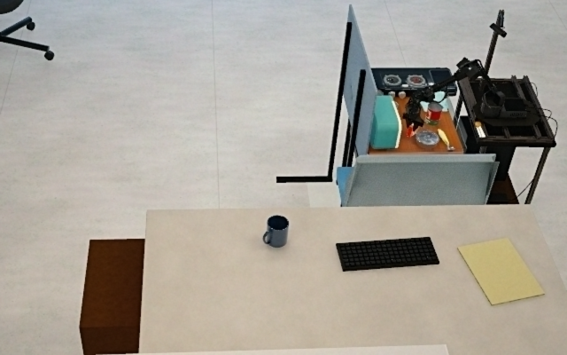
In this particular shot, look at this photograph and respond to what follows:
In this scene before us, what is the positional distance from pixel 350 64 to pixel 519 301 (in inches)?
55.50

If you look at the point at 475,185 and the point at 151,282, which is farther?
the point at 475,185

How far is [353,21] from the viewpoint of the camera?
3.74m

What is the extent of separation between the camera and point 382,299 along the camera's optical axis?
114.50 inches

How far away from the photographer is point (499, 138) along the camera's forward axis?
3697 mm

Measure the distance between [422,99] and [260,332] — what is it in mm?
1257

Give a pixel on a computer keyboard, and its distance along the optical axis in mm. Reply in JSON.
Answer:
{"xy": [380, 258], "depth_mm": 3025}

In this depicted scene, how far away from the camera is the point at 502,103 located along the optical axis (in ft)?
12.03

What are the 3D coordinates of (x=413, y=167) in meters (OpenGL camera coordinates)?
(0.531, 0.042, -3.428)

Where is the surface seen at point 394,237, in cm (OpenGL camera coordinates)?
(41.6, -22.4, -313.5)

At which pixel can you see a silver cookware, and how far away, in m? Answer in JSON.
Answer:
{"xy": [426, 139], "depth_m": 3.577}

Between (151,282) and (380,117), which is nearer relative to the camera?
(151,282)

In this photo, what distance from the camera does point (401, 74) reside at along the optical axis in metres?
3.91

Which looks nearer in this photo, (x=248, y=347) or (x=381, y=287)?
(x=248, y=347)

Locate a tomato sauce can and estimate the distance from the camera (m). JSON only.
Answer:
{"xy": [436, 108], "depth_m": 3.670}

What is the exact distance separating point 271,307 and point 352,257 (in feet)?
1.21

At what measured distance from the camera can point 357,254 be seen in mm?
3042

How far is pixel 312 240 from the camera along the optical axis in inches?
121.89

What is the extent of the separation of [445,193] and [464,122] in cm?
66.5

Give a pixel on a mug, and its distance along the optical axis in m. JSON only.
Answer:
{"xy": [275, 227], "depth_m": 3.090}

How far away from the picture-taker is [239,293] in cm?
289.1
